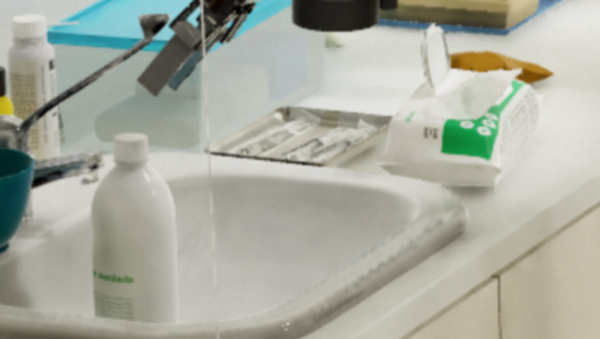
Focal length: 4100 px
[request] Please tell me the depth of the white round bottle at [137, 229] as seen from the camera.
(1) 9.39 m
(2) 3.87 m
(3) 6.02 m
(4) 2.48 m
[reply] (2)
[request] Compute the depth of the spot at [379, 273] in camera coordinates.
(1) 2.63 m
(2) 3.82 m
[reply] (2)
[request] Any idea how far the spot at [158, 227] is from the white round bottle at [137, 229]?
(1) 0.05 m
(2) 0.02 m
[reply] (2)
